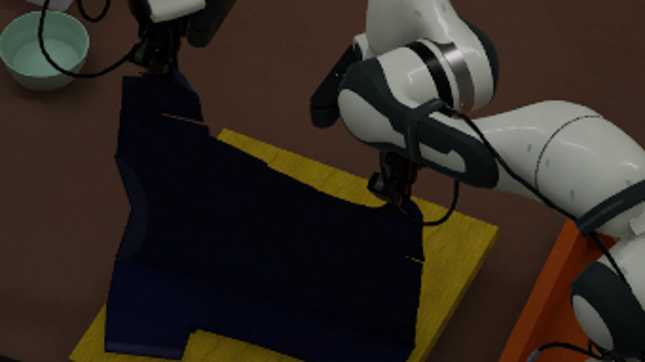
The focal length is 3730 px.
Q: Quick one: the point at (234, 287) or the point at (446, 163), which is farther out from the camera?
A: The point at (234, 287).
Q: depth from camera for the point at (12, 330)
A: Approx. 4.69 m.
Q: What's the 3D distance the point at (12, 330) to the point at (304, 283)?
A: Approx. 0.39 m.
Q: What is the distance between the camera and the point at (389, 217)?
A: Approx. 4.40 m.
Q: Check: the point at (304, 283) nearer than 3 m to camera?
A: No.
